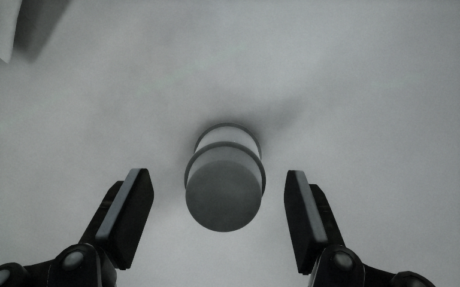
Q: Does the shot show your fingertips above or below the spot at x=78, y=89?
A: In the shot, the fingertips are below the spot at x=78, y=89.
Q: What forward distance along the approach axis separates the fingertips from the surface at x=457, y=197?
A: 2.1 centimeters along the approach axis.
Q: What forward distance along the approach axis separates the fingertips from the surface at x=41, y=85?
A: 5.6 centimeters along the approach axis.
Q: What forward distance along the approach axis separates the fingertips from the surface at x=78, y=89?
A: 5.5 centimeters along the approach axis.
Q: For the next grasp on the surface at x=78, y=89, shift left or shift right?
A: Hmm, left.
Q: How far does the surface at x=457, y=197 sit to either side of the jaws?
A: Probably 16.2 centimeters right.
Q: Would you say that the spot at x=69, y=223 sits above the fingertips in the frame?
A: No.
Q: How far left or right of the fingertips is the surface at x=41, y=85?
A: 11.5 centimeters left or so.
